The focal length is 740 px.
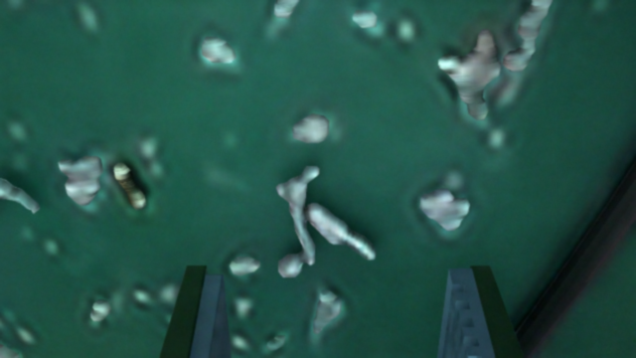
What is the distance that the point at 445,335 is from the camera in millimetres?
131

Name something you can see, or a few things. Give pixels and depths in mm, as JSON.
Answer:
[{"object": "black cord", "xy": [551, 312], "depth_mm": 161}]

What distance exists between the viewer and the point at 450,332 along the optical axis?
0.414 feet

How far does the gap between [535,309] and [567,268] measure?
0.045 ft

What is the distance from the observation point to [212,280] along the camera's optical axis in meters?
0.13

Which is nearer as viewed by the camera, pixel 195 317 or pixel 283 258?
pixel 195 317

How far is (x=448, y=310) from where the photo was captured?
0.13 metres

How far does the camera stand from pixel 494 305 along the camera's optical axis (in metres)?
0.12

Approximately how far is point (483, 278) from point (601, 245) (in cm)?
3.8

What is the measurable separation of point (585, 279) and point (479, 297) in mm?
45

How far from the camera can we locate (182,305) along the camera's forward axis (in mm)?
120

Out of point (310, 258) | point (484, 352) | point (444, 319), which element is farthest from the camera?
point (310, 258)

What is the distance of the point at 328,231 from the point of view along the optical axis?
152mm

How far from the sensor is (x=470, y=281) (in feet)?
0.41

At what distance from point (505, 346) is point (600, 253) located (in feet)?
0.16

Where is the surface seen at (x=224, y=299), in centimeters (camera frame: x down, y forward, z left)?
(2.1, 12.9, 1.6)

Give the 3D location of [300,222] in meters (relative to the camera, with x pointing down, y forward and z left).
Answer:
(0.009, 0.152, 0.004)

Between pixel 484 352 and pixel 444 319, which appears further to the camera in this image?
pixel 444 319
